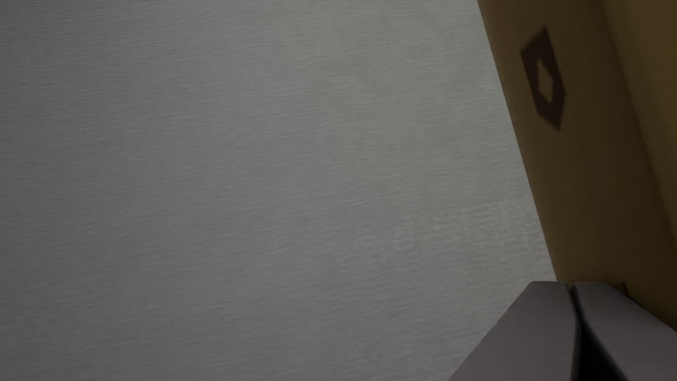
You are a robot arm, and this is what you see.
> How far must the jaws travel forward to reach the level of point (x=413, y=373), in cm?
10.3 cm.
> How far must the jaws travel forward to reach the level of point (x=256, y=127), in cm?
16.8 cm.
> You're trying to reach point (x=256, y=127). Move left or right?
Left.
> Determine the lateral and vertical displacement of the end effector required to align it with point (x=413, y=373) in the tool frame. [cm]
Left by 2.4 cm / down by 7.2 cm.
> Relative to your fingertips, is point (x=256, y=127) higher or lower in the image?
Higher.
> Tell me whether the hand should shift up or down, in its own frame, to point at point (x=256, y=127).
Down.
